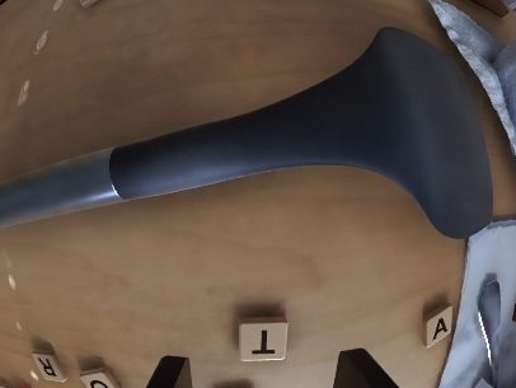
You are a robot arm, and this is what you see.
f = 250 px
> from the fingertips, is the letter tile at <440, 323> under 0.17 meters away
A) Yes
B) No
A)
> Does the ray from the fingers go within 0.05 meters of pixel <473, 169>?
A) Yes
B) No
B)
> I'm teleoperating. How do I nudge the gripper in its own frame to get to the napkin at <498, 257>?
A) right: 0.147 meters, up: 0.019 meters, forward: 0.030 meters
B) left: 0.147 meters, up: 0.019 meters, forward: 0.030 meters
A)
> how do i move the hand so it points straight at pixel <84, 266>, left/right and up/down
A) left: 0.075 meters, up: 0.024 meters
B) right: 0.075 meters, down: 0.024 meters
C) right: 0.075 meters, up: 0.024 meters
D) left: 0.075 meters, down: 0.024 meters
A)
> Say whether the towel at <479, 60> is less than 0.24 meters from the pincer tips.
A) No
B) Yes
B)
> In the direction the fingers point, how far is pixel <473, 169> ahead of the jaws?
0.017 meters
